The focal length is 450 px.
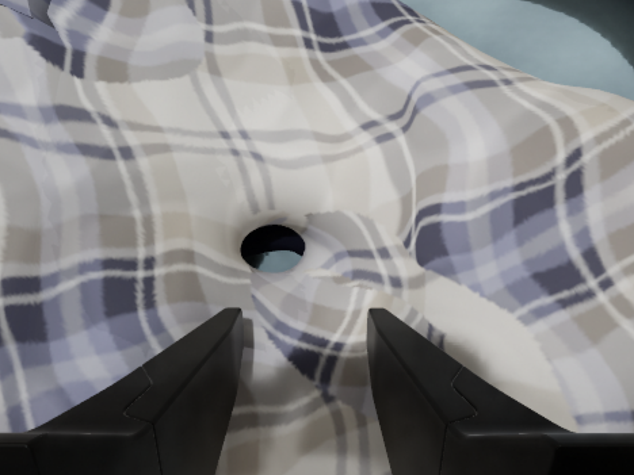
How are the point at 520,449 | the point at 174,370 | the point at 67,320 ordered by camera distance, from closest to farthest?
the point at 520,449, the point at 174,370, the point at 67,320

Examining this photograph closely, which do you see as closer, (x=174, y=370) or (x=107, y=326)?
(x=174, y=370)

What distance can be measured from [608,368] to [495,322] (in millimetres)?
22

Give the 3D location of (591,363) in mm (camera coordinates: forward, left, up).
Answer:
(90, -54, -25)

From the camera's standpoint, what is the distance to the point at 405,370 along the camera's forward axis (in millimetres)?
80

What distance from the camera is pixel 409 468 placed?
80mm

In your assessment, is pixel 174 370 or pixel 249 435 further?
pixel 249 435

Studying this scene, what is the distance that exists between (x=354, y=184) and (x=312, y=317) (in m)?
0.040

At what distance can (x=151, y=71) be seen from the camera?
4.68 inches

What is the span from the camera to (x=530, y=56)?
0.519 feet

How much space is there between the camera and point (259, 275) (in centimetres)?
14.0

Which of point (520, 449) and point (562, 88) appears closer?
point (520, 449)

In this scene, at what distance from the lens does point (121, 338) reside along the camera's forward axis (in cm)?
10.3

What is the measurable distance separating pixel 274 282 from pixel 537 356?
7.5 cm

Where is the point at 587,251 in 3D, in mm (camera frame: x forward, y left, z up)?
(95, -56, -3)

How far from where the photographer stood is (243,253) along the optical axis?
15.9cm

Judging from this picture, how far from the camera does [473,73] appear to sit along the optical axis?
0.130 meters

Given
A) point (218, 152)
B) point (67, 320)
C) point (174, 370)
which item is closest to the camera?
point (174, 370)

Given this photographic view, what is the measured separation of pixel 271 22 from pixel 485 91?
0.225 feet

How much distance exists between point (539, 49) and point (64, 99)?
0.486 feet

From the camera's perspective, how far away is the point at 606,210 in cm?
9.6

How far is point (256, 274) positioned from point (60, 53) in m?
0.076

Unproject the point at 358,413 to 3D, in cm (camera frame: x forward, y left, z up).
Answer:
(11.0, -1.0, -4.3)
